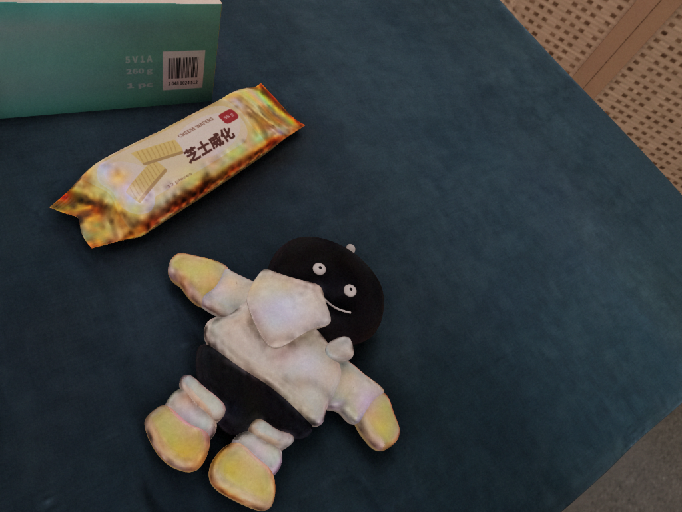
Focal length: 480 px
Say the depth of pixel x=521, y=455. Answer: From the viewpoint of this photo, pixel x=521, y=455 is 0.342 metres away.
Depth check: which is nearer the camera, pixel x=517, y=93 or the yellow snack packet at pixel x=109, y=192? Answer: In this photo, of pixel x=517, y=93 and the yellow snack packet at pixel x=109, y=192, the one closer to the camera is the yellow snack packet at pixel x=109, y=192.
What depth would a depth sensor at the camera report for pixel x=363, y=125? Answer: Measured from the camera, pixel x=363, y=125 is 0.472 metres away.
